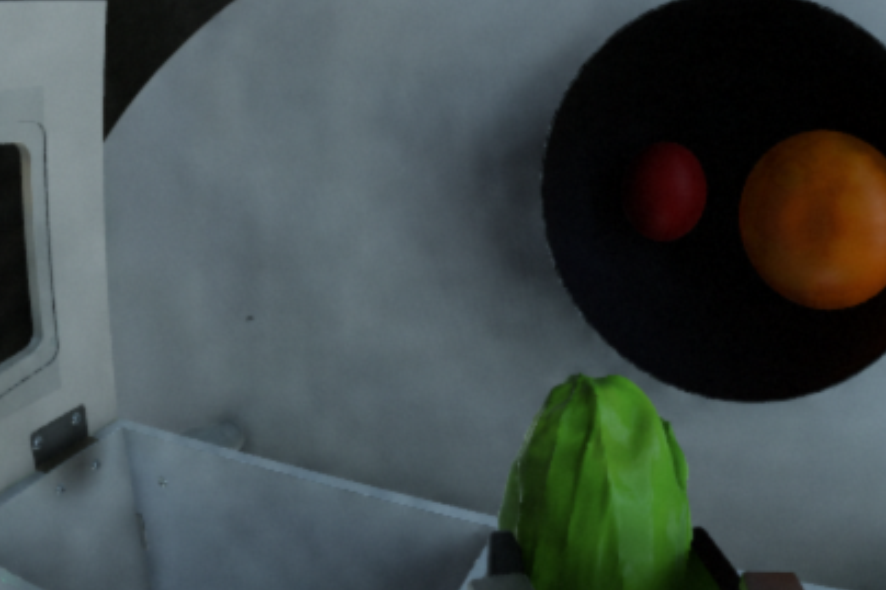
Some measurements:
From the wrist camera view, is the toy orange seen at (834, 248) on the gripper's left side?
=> No
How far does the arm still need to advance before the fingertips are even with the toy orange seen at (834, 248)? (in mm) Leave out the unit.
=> 129
